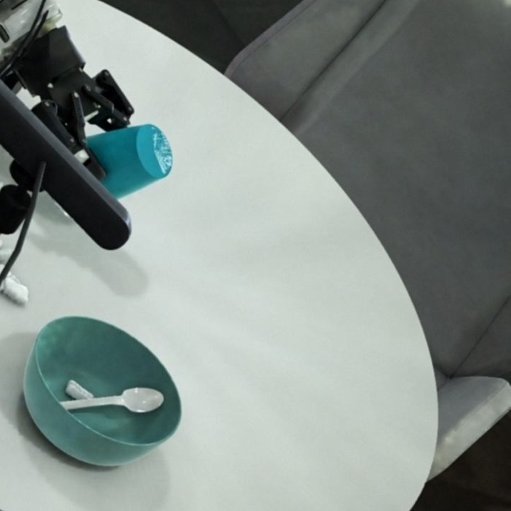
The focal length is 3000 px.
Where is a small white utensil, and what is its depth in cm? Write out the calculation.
Pixel: (139, 404)
Edges: (80, 400), (163, 400)
Span in pixels = 163 - 80 = 83 px
Actual span ~ 9.0 cm
Distance = focal length * actual span / span in pixels = 3000 * 9.0 / 83 = 325.3 cm
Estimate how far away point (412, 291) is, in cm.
400.9
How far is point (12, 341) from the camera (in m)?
3.132
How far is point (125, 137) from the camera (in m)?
3.234
